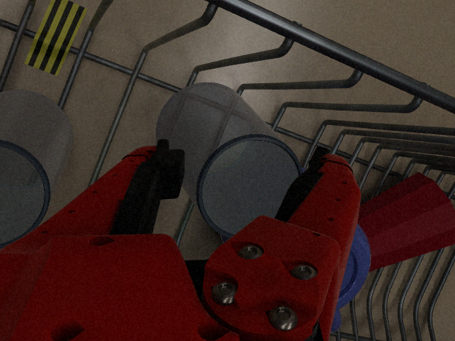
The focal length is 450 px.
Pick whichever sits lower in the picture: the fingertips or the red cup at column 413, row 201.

the red cup at column 413, row 201

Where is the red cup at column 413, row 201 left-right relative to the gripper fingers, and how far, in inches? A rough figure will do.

right: 4 in

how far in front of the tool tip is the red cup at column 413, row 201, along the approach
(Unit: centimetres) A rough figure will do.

5 cm

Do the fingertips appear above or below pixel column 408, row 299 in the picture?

above

